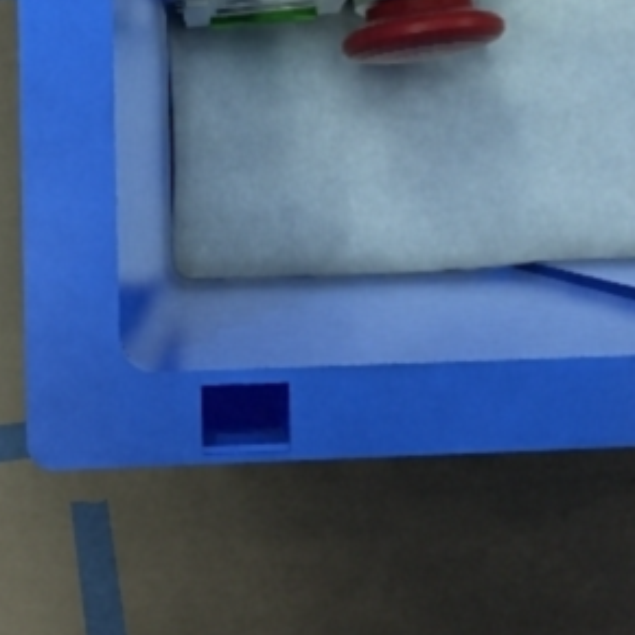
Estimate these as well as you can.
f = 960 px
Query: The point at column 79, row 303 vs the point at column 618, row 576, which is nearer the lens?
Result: The point at column 79, row 303.
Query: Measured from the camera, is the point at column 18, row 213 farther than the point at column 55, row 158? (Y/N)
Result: Y.
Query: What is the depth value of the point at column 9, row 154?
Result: 25.7 centimeters.
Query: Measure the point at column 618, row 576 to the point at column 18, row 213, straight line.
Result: 19.7 centimeters.
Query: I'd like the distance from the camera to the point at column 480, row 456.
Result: 28.4 centimeters.
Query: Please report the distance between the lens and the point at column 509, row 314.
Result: 17.6 centimeters.
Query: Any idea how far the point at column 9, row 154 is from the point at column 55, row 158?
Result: 14.6 centimeters.
